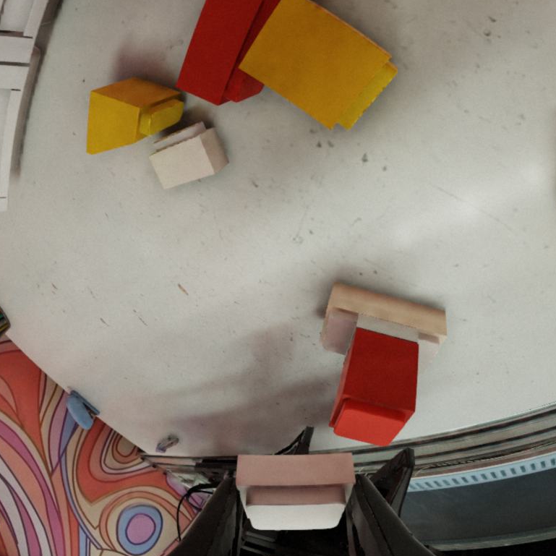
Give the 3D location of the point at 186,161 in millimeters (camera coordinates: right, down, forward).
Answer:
(-42, -53, 150)

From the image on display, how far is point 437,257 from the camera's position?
156mm

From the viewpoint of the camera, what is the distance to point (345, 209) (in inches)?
6.22

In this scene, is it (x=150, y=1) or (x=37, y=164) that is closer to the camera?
(x=150, y=1)

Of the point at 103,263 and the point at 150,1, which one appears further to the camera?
the point at 103,263

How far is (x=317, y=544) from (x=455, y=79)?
254 millimetres

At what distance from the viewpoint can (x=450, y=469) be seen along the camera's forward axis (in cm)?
29.0

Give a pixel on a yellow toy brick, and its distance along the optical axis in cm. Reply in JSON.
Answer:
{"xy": [155, 108], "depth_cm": 13.0}

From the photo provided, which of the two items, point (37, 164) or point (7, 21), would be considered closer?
point (7, 21)

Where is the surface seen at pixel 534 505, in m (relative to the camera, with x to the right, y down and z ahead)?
(0.355, 0.314, 0.315)

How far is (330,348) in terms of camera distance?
0.604 feet

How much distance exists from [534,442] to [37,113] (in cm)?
46.6

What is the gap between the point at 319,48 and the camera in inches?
3.59

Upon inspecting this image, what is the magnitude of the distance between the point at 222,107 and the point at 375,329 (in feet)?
0.414

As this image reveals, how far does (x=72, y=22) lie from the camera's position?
130 millimetres

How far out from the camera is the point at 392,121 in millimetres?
126

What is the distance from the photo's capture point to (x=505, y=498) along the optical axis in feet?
1.032

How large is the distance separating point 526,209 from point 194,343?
0.790ft
